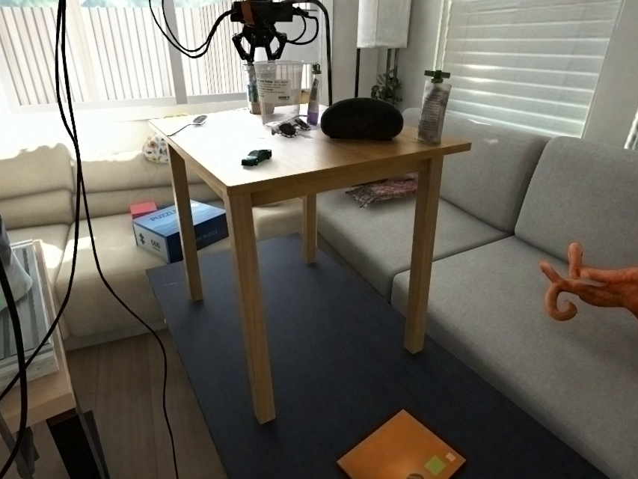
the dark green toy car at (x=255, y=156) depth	0.67 m
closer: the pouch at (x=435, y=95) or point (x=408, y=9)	the pouch at (x=435, y=95)
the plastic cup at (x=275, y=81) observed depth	0.88 m
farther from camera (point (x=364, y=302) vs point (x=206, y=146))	point (x=364, y=302)
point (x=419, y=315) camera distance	1.00 m
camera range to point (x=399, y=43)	2.41 m
